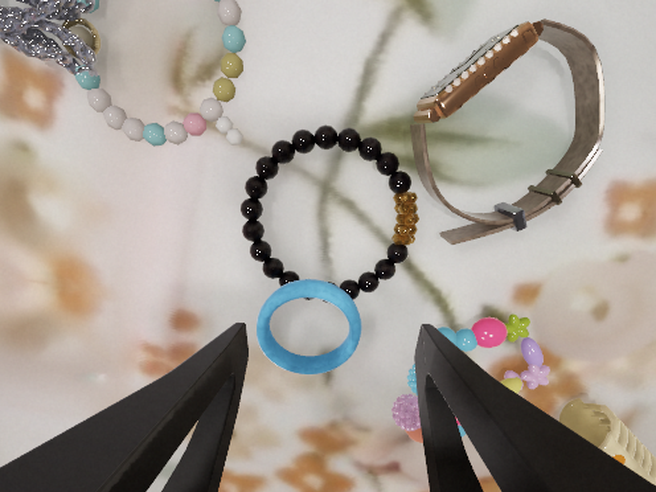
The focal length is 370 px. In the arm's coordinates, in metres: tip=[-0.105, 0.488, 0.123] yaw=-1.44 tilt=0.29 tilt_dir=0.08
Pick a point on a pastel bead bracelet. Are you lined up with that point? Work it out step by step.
Pastel bead bracelet: at (152, 131)
Going straight down, the gripper lands at: (332, 301)
Gap right in the picture ~ -0.062 m
Gap up in the picture ~ 0.059 m
Picture right, in the arm's axes = (cos(yaw), sin(yaw)) = (cos(-1.44), sin(-1.44)) = (0.130, -0.991)
Picture up, in the arm's axes = (-sin(yaw), cos(yaw)) = (0.991, 0.130)
Move = gap right * picture right + gap up * picture up = -0.062 * (0.130, -0.991) + 0.059 * (0.991, 0.130) = (0.050, 0.069) m
Target = tip + move = (-0.105, 0.488) + (0.050, 0.069) = (-0.055, 0.557) m
Length of the move = sqrt(0.050**2 + 0.069**2) = 0.085 m
Lined up (within 0.02 m)? 0.085 >= 0.02, so no
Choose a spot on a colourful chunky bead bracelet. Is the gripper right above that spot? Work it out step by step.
Colourful chunky bead bracelet: at (484, 327)
Going straight down, the gripper lands at: (332, 301)
Gap right in the picture ~ 0.057 m
Gap up in the picture ~ -0.003 m
Picture right, in the arm's axes = (cos(yaw), sin(yaw)) = (cos(-1.44), sin(-1.44)) = (0.130, -0.991)
Picture up, in the arm's axes = (-sin(yaw), cos(yaw)) = (0.991, 0.130)
Move = gap right * picture right + gap up * picture up = 0.057 * (0.130, -0.991) + (-0.003) * (0.991, 0.130) = (0.004, -0.057) m
Target = tip + move = (-0.105, 0.488) + (0.004, -0.057) = (-0.101, 0.431) m
Length of the move = sqrt(0.004**2 + (-0.057)**2) = 0.057 m
Lined up (within 0.02 m)? 0.057 >= 0.02, so no
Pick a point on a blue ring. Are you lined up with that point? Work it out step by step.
Blue ring: at (310, 363)
Going straight down, the gripper lands at: (332, 301)
Gap right in the picture ~ -0.008 m
Gap up in the picture ~ -0.023 m
Picture right, in the arm's axes = (cos(yaw), sin(yaw)) = (cos(-1.44), sin(-1.44)) = (0.130, -0.991)
Picture up, in the arm's axes = (-sin(yaw), cos(yaw)) = (0.991, 0.130)
Move = gap right * picture right + gap up * picture up = -0.008 * (0.130, -0.991) + (-0.023) * (0.991, 0.130) = (-0.024, 0.005) m
Target = tip + move = (-0.105, 0.488) + (-0.024, 0.005) = (-0.129, 0.493) m
Length of the move = sqrt((-0.024)**2 + 0.005**2) = 0.025 m
Lined up (within 0.02 m)? 0.025 >= 0.02, so no
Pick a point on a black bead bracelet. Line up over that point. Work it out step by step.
Black bead bracelet: at (351, 136)
Going straight down, the gripper lands at: (332, 301)
Gap right in the picture ~ 0.003 m
Gap up in the picture ~ 0.061 m
Picture right, in the arm's axes = (cos(yaw), sin(yaw)) = (cos(-1.44), sin(-1.44)) = (0.130, -0.991)
Picture up, in the arm's axes = (-sin(yaw), cos(yaw)) = (0.991, 0.130)
Move = gap right * picture right + gap up * picture up = 0.003 * (0.130, -0.991) + 0.061 * (0.991, 0.130) = (0.061, 0.005) m
Target = tip + move = (-0.105, 0.488) + (0.061, 0.005) = (-0.044, 0.493) m
Length of the move = sqrt(0.061**2 + 0.005**2) = 0.061 m
Lined up already (within 0.02 m)? 0.061 >= 0.02, so no
